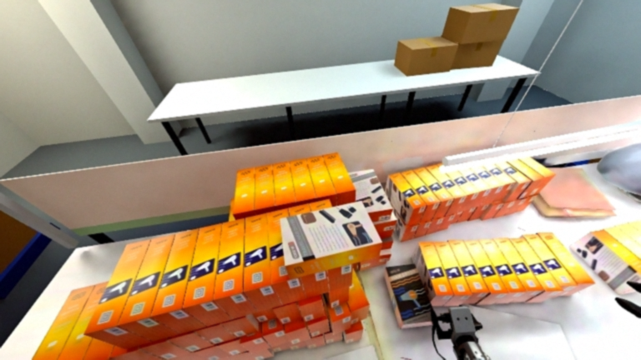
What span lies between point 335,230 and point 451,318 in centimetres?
42.9

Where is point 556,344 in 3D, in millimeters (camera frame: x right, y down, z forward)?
(721, 504, 682)

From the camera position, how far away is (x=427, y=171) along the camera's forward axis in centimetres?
93.5

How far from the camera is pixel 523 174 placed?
35.27 inches

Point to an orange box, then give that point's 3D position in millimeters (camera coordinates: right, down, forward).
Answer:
(562, 281), at (770, 322, 708)

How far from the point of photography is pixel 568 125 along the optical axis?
3.395 ft

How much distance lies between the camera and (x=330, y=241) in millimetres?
429

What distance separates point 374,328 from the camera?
29.39 inches

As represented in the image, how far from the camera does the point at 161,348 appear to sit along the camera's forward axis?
19.24 inches

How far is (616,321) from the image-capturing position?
0.719m

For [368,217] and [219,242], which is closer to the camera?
[368,217]

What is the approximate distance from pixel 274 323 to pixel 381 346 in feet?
1.213

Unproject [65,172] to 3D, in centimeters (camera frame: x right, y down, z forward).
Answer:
(-93.2, -2.6, 81.5)

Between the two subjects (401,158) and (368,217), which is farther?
(401,158)

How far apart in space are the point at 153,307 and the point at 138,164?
0.634 metres

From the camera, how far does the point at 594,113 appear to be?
100.8 cm

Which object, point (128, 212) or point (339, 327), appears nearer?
point (339, 327)

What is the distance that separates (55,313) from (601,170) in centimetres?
244.5
